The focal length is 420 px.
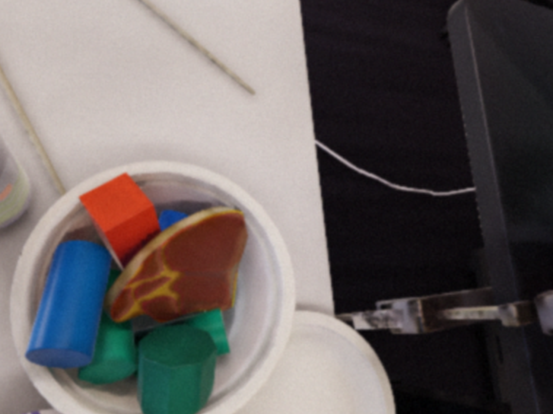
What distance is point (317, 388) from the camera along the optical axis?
30.9 cm

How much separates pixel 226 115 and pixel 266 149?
0.042m

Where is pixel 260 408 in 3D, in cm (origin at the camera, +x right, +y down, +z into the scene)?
(-1.1, 14.2, 29.0)

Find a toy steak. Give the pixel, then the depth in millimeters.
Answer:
[164, 277], 237 millimeters

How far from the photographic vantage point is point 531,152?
0.247 metres

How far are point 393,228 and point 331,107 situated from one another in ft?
1.397

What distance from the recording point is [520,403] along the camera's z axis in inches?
8.17

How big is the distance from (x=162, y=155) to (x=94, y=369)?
159 millimetres

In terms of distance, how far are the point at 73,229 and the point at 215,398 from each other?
125 mm

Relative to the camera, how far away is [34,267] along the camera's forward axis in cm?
21.4

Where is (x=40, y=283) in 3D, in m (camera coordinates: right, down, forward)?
(-0.124, 0.041, 0.221)

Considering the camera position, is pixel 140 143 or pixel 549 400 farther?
pixel 140 143

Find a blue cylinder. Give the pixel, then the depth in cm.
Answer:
(67, 338), 19.2 cm

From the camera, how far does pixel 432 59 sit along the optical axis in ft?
5.099

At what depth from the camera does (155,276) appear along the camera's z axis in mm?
232

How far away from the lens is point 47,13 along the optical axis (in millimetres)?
312

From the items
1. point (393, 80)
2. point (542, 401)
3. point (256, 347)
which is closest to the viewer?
point (542, 401)

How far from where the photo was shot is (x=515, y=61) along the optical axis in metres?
0.264

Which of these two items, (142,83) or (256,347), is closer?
(256,347)
